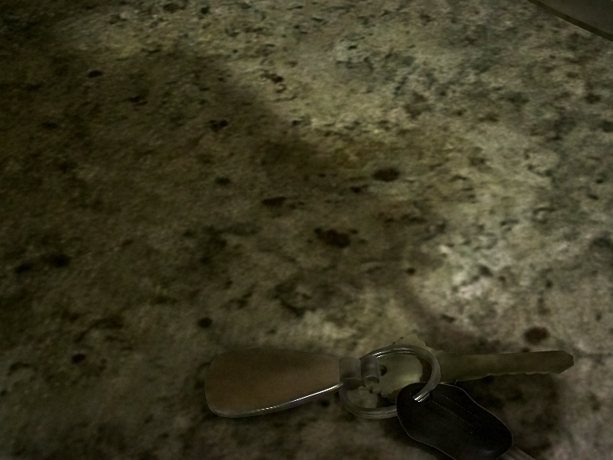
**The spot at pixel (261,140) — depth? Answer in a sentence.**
The camera is 45.5 cm from the spot at pixel (261,140).

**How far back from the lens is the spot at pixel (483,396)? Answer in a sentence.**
The depth is 35.2 cm.

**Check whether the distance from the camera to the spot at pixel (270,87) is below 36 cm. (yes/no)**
no

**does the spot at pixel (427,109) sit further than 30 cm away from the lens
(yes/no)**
yes

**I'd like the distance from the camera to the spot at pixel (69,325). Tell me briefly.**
Depth: 38.6 cm.

